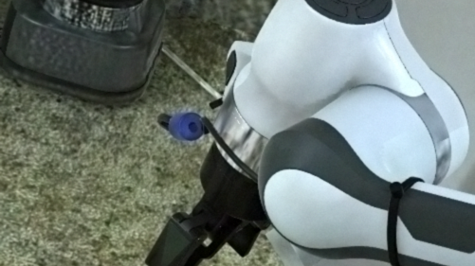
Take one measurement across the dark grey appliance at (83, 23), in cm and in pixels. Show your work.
Real size ≈ 18.2 cm
Edge pixels: (10, 1), (162, 47)
Size in pixels = √((162 - 10)² + (47 - 1)²) = 159 px
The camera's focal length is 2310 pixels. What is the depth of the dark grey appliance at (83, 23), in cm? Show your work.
Distance = focal length · real size / size in pixels = 2310 · 18.2 / 159 = 264.4 cm
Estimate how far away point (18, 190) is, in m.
2.392
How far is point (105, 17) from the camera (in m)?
2.514
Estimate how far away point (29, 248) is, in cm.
232.0
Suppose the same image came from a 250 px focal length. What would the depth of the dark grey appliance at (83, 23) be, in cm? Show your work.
Distance = focal length · real size / size in pixels = 250 · 18.2 / 159 = 28.6 cm
